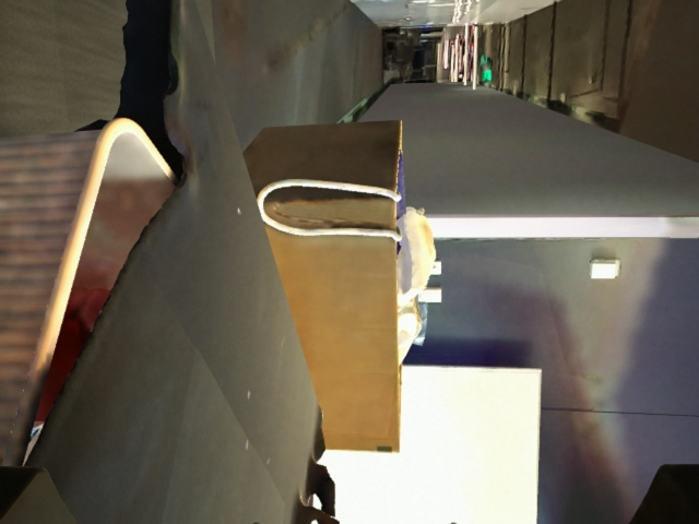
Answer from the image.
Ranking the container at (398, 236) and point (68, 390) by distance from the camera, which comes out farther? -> the container at (398, 236)
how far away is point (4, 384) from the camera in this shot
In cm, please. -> 19.0 cm
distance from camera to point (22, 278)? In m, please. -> 0.209 m
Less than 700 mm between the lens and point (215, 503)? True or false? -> true
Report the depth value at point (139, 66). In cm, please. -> 33.9 cm
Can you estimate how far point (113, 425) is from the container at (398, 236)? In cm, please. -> 54.3 cm
